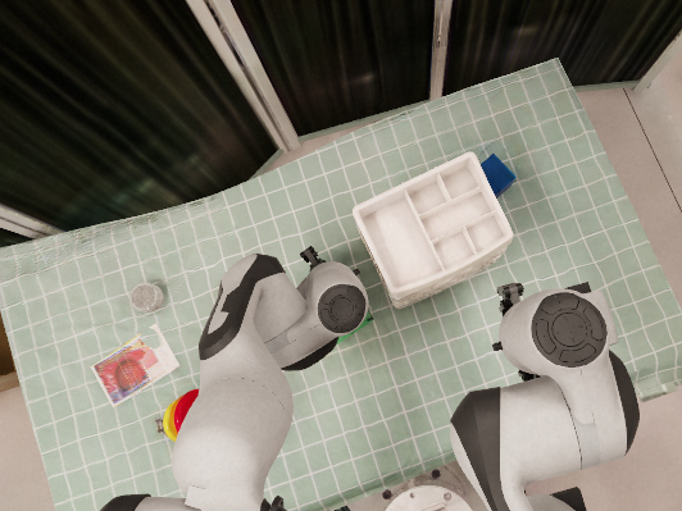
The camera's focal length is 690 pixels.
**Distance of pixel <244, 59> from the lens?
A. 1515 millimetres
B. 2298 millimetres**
A.

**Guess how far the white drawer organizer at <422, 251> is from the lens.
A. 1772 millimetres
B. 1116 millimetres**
B.

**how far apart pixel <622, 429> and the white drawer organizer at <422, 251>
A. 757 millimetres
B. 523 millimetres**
B.

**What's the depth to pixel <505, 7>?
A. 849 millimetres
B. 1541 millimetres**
B.

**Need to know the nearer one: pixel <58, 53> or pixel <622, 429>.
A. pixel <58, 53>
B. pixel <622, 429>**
B.

